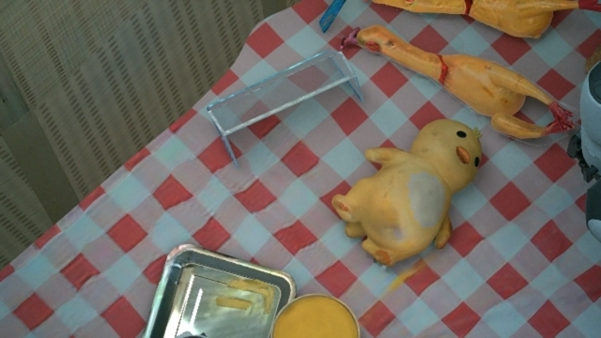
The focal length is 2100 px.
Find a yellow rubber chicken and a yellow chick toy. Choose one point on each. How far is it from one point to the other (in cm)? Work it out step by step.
Yellow rubber chicken: pixel (499, 93), depth ≈ 283.1 cm
Yellow chick toy: pixel (435, 168), depth ≈ 277.6 cm
Gap in the image plane ≈ 13.5 cm
Depth gap = 283.1 − 277.6 = 5.5 cm
Distance = √(gap in the image plane² + depth gap²) = √(13.5² + 5.5²) = 14.6 cm
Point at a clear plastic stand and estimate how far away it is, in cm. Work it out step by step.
Location: (291, 87)
Edge pixels: (221, 138), (354, 71)
Apparent size = √((354 − 221)² + (138 − 71)²) = 149 px
Actual size ≈ 19.9 cm
Distance from the camera = focal length × actual size / apparent size = 2100 × 19.9 / 149 = 280.5 cm
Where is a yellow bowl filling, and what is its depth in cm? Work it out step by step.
Location: (290, 318)
Edge pixels: (279, 317), (352, 317)
Apparent size = 352 − 279 = 73 px
Actual size ≈ 9.6 cm
Distance from the camera = focal length × actual size / apparent size = 2100 × 9.6 / 73 = 276.2 cm
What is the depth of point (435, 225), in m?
2.764
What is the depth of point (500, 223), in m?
2.835
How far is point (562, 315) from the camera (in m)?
2.780
